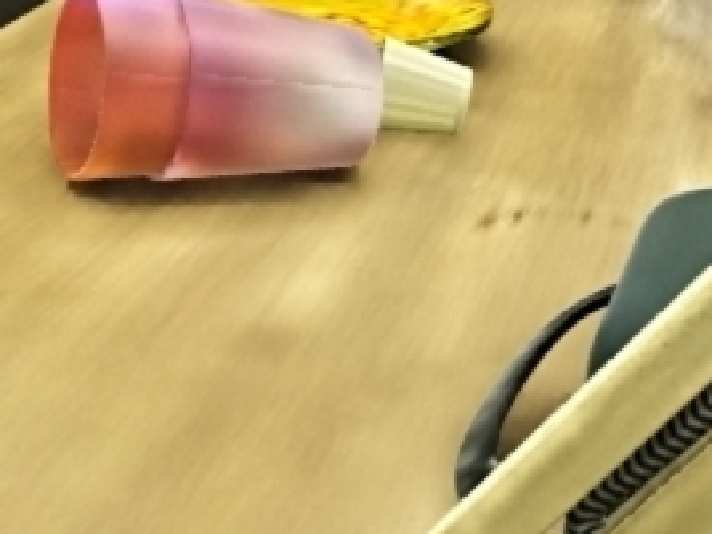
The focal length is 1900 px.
Q1. how far away is pixel 150,402 from the camera in this shot
A1. It's about 57.4 cm away.

Q2. is pixel 673,487 closer than 16 cm to the camera
Reply YES or NO.
A2. NO.

Q3. For pixel 158,51 and pixel 599,43, whose distance to the camera is larger?
A3. Pixel 599,43 is farther.

Q4. Work out how far pixel 65,139 is from the camera's viewpoint.
A4. Looks like 75.6 cm.

